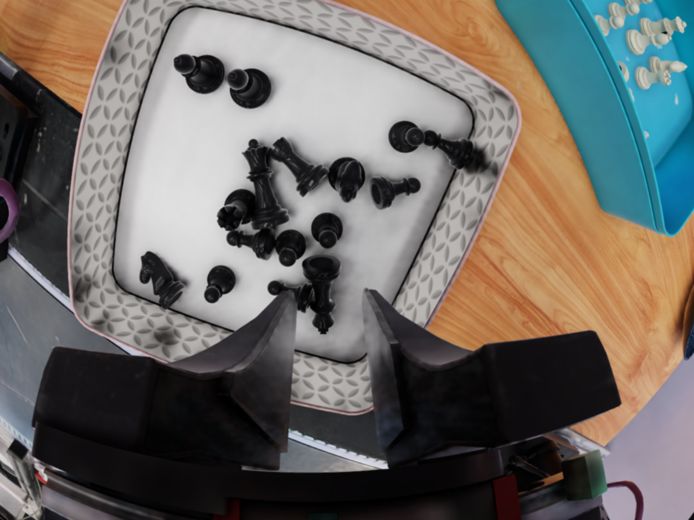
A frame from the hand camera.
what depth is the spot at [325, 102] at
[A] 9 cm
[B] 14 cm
B
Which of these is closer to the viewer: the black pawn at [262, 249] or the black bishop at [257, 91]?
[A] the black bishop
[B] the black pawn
A
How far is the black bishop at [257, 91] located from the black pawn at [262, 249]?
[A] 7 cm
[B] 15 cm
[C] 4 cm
A
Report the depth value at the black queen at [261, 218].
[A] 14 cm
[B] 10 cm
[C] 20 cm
A
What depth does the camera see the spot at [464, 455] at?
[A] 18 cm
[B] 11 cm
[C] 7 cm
C
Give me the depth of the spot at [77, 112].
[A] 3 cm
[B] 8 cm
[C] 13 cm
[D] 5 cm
C
